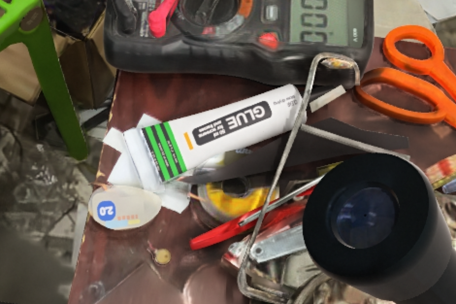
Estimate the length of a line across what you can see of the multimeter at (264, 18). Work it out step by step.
Real size ≈ 18.4 cm
Opposite edges: (104, 24), (373, 15)
Size in the image = √((373 − 104)² + (24 − 15)²) = 269 px
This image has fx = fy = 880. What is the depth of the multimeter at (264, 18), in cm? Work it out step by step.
Distance from the camera = focal length × real size ÷ size in the image = 880 × 18.4 ÷ 269 = 60.2 cm
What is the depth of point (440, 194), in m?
0.580
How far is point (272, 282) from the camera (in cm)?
56.1
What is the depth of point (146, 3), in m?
0.609
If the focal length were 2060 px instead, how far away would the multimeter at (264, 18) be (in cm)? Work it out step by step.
Distance from the camera = focal length × real size ÷ size in the image = 2060 × 18.4 ÷ 269 = 140.9 cm
